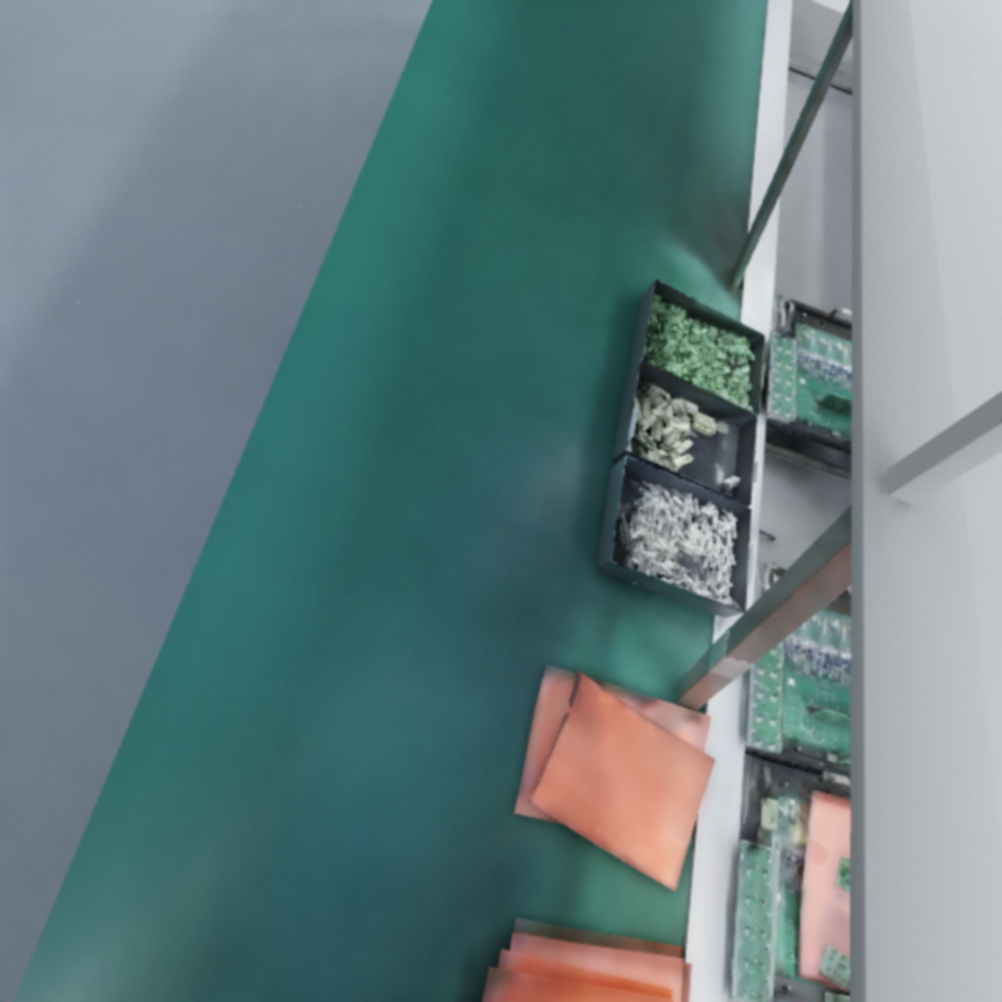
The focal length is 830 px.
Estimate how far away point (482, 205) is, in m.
1.281
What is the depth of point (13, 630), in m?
1.556
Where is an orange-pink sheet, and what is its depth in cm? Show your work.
Pixel: (600, 750)
Edge pixels: (588, 840), (660, 726)
Size in the image = √((660 − 588)² + (840 − 726)²) = 135 px
Real size ≈ 16.9 cm
Depth = focal length × real size ÷ size in the image = 830 × 16.9 ÷ 135 = 103.9 cm
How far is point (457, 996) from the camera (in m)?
0.827
